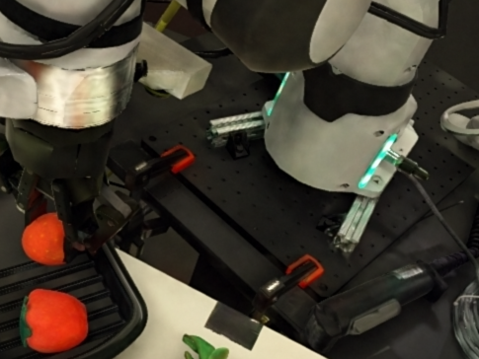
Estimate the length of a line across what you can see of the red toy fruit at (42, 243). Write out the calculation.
Actual span ~ 4.1 cm
Opposite edges: (41, 216), (44, 264)
Span in the image = sqrt((44 - 41)**2 + (264 - 216)**2) = 48 px
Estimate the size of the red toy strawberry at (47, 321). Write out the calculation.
Actual span ~ 5.3 cm
Opposite edges: (19, 321), (86, 321)
Span in the image = 86 - 19 = 67 px
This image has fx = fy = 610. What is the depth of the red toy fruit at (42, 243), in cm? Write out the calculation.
Depth = focal length * actual span / span in the image = 610 * 4.1 / 48 = 52.1 cm
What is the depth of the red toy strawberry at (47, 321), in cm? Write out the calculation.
Depth = focal length * actual span / span in the image = 610 * 5.3 / 67 = 48.3 cm
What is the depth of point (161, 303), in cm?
57.4
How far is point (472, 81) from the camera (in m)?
1.05
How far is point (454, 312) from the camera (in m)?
0.69
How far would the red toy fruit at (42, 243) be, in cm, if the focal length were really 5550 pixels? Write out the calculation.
Depth = focal length * actual span / span in the image = 5550 * 4.1 / 48 = 474.1 cm
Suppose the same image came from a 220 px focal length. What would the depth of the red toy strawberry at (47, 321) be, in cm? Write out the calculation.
Depth = focal length * actual span / span in the image = 220 * 5.3 / 67 = 17.4 cm
